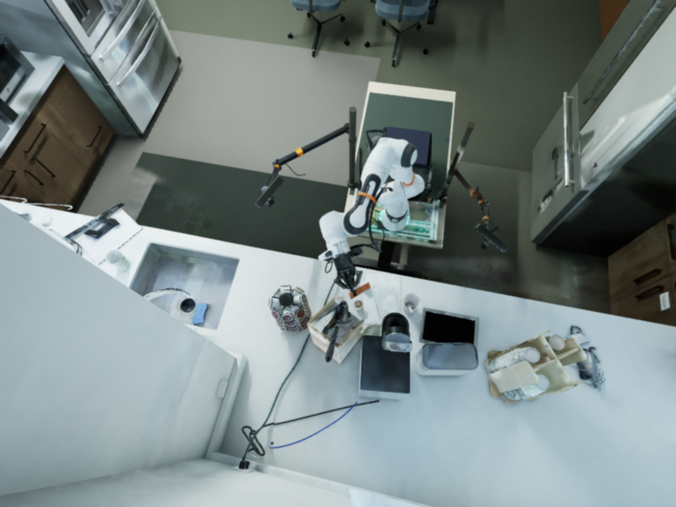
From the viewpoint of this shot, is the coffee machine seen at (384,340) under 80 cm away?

No.

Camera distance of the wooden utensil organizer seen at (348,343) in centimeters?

Approximately 177 cm.

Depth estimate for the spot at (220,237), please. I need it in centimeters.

Approximately 325 cm.

